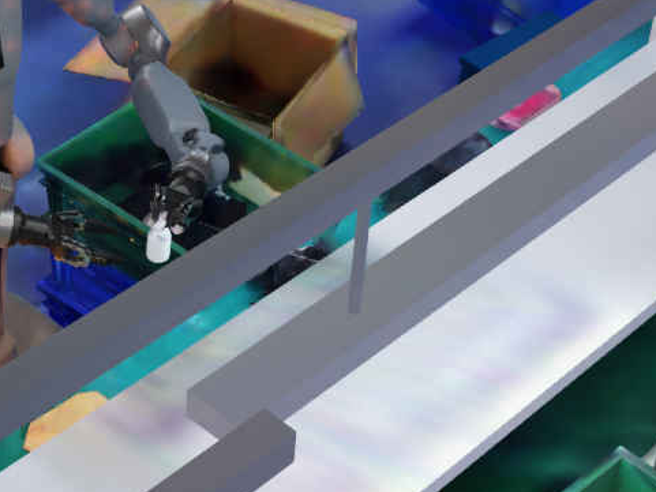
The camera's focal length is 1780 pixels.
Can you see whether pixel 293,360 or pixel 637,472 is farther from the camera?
pixel 637,472

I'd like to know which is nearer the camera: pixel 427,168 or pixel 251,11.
pixel 427,168

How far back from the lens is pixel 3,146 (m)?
3.28

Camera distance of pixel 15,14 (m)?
3.05

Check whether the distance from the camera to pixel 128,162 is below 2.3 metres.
No.

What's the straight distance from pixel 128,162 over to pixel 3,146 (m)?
0.80

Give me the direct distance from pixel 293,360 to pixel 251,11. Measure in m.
3.26

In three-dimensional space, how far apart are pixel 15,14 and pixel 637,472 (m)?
1.29

